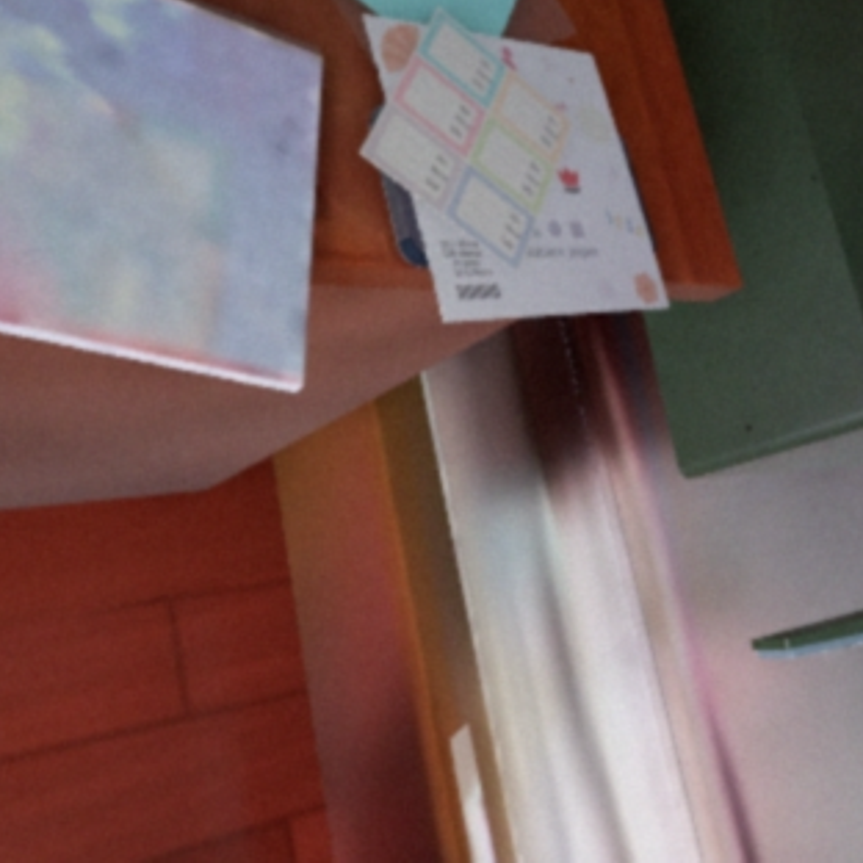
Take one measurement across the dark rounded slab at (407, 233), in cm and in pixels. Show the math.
True span ~ 3.8 cm
Edges: (394, 180), (416, 265)
Apparent span = sqrt((416 - 394)**2 + (265 - 180)**2) = 88 px
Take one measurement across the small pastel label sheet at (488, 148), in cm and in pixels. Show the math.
True span ~ 8.9 cm
Edges: (398, 79), (547, 193)
Apparent span = sqrt((547 - 398)**2 + (193 - 79)**2) = 188 px
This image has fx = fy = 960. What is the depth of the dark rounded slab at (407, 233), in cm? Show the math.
Depth = focal length * true span / apparent span = 960 * 3.8 / 88 = 41.5 cm
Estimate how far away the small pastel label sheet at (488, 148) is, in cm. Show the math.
Depth = focal length * true span / apparent span = 960 * 8.9 / 188 = 45.4 cm
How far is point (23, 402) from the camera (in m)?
0.624
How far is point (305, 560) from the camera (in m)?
1.093
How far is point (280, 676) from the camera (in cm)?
108.0
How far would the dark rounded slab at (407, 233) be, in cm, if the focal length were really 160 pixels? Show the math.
Depth = focal length * true span / apparent span = 160 * 3.8 / 88 = 6.9 cm
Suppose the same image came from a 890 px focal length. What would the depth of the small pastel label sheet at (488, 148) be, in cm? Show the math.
Depth = focal length * true span / apparent span = 890 * 8.9 / 188 = 42.1 cm
